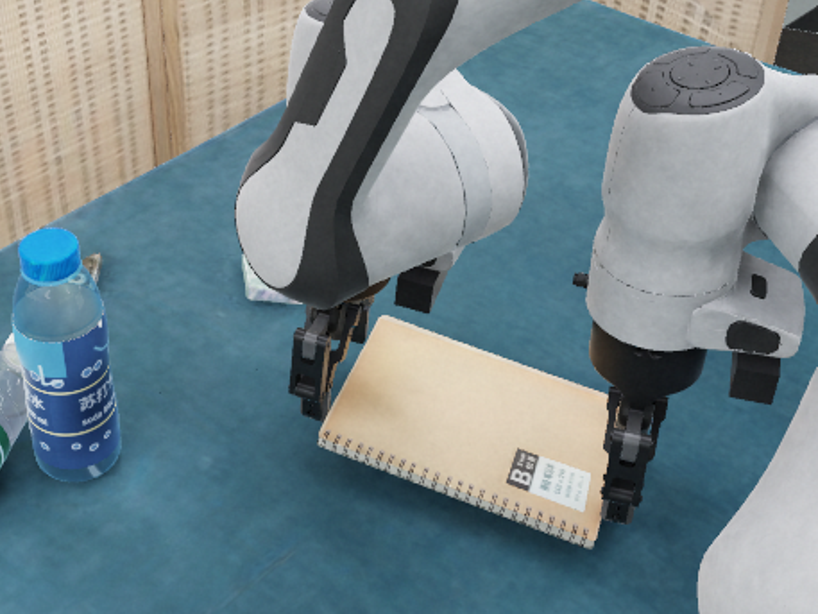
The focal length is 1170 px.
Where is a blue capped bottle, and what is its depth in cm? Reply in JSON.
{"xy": [43, 328], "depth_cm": 81.1}
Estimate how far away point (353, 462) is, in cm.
92.2
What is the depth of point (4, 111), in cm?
141.2
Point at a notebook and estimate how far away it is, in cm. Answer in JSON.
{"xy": [439, 396], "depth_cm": 92.3}
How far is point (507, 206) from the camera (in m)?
0.692
